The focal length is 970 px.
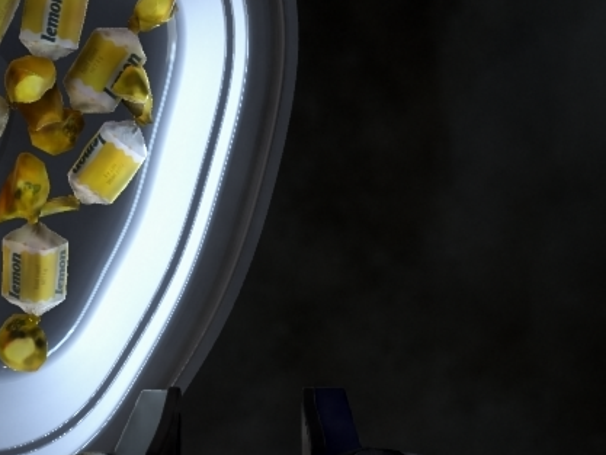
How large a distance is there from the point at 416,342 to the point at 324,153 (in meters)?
0.07

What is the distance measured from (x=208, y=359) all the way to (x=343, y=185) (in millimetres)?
65

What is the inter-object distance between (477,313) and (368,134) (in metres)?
0.07

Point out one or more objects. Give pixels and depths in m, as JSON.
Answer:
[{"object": "sweet", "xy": [32, 260], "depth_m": 0.252}]

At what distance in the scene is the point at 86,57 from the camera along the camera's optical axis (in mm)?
249

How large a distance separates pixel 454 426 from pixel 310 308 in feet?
0.20

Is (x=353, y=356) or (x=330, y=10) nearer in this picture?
(x=330, y=10)

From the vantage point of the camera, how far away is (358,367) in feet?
0.97

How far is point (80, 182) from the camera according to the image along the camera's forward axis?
0.25 m

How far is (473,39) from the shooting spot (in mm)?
282

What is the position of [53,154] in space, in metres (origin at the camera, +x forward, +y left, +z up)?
(0.257, 0.067, 0.019)

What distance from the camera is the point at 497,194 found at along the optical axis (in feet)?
0.96

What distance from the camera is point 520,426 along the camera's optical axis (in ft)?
1.02

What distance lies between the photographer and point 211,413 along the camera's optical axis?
288 millimetres

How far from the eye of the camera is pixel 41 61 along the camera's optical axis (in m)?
0.24

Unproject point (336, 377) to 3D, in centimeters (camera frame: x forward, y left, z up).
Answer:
(29.4, -1.0, -4.6)
